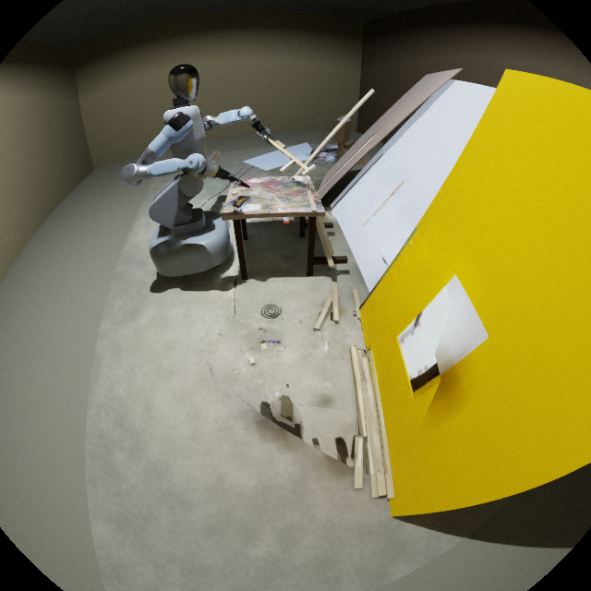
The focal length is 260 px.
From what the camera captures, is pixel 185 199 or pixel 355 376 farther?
pixel 185 199

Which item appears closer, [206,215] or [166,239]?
[166,239]

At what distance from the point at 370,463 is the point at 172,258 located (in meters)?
1.501

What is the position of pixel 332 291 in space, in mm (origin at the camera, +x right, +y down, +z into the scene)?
(226, -25, 1551)

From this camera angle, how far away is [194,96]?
40.91 inches

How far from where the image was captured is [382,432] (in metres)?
0.953

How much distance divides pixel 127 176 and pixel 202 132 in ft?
1.588

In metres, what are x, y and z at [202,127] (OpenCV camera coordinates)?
(-0.512, -0.925, 1.158)

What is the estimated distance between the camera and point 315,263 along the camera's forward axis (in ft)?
5.281

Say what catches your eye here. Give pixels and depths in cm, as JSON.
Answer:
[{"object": "wooden strips", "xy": [320, 319], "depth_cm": 140.8}, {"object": "tan wooden strip", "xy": [281, 149], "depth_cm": 152.0}]

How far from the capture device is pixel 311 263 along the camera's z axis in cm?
160.7

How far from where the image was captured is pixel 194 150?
120.6cm

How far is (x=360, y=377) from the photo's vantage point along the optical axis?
117.1 centimetres

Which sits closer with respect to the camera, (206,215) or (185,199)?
(185,199)

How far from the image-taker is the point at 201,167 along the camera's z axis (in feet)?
3.304

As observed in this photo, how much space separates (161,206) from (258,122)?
859mm

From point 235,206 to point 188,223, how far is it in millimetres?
381

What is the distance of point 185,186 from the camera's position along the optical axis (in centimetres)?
129.6
